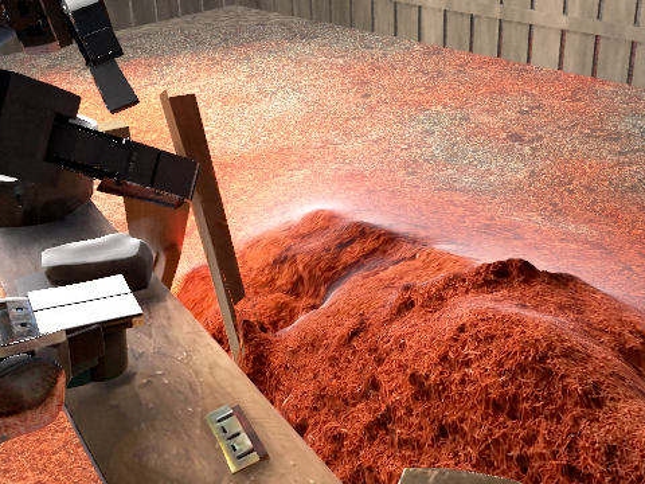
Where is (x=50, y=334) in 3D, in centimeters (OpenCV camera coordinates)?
(-23.5, 7.9, 74.8)

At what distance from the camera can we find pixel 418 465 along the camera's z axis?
4.302 feet

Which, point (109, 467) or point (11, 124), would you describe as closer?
point (11, 124)

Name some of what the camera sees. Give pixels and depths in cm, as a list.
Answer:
- slotted metal plate (243, 448): 72.6 cm

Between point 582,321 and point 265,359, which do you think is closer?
point 582,321

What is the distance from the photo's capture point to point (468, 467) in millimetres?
1241

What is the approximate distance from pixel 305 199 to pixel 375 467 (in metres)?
1.319

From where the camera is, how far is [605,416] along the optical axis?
115.2cm

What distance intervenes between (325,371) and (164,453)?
888mm

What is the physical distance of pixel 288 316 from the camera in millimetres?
1999

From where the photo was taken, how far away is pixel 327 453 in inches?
58.51

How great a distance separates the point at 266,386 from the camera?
1.771 metres

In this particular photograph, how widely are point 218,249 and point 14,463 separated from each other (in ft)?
2.062

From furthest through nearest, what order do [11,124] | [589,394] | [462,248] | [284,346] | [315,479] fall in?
1. [462,248]
2. [284,346]
3. [589,394]
4. [315,479]
5. [11,124]

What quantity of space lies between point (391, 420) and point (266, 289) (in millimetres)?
766

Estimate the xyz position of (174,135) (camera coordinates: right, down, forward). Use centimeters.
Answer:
(-30.7, -22.1, 180.9)

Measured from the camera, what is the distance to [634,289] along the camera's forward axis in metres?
1.927

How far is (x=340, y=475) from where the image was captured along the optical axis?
1443 mm
